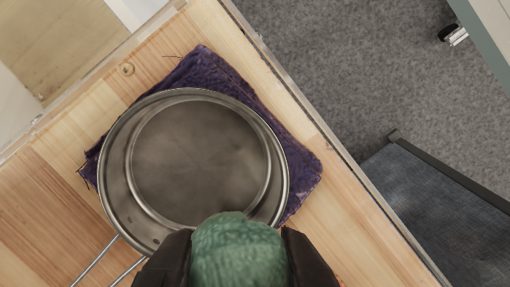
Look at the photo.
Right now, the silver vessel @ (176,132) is 7.6 cm from the gripper tips.
